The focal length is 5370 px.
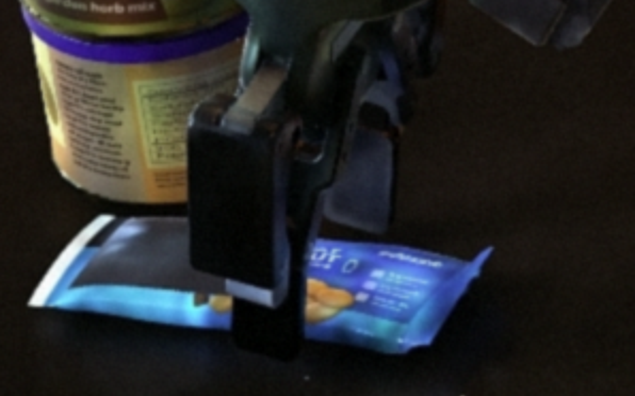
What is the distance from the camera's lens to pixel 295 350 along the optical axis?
5.240 ft

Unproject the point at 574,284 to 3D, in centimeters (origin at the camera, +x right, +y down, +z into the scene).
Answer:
(7.8, 2.6, 163.3)

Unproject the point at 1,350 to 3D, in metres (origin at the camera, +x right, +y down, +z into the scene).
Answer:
(-0.097, 0.047, 1.642)

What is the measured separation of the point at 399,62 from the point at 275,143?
0.087 meters

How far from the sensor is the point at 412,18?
1.643 meters

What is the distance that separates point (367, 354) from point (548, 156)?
0.114m

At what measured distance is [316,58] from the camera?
5.053ft

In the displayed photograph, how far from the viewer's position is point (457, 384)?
5.240 feet

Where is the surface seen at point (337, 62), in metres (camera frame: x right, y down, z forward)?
(0.006, -0.039, 1.559)

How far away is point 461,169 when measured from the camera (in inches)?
66.66

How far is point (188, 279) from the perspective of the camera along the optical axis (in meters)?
1.639

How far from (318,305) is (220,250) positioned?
78 millimetres

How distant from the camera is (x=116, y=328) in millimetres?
1644

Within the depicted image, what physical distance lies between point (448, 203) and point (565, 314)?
0.075 m

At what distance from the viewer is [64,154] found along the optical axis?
5.597 ft

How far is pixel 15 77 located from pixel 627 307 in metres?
0.257

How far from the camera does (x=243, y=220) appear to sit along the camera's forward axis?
153.8cm
